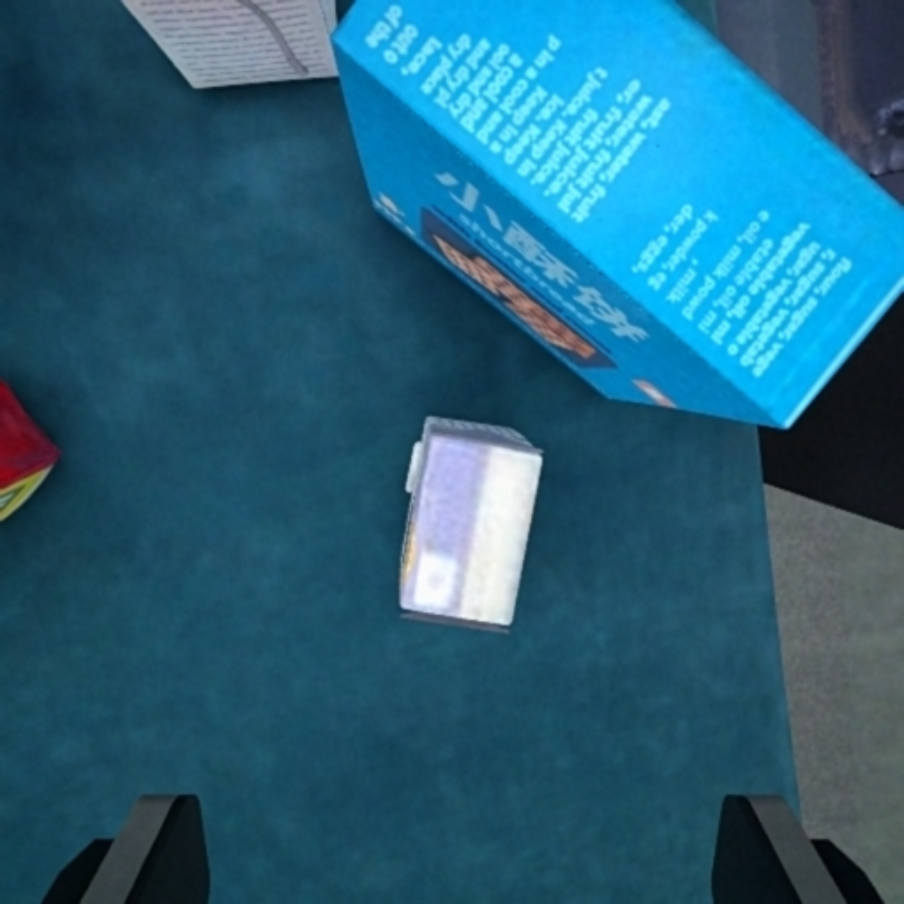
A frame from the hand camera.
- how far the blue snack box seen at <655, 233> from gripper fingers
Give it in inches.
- That's about 5.0 inches.
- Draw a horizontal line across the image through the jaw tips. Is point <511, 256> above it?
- Yes.
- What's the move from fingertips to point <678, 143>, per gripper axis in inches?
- You'd move 2.0 inches to the right, 4.0 inches up and 3.6 inches forward.
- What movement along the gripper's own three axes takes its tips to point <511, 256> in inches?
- It needs 0.6 inches to the right, 2.9 inches up and 5.4 inches forward.
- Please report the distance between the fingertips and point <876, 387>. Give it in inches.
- 15.3 inches, roughly.
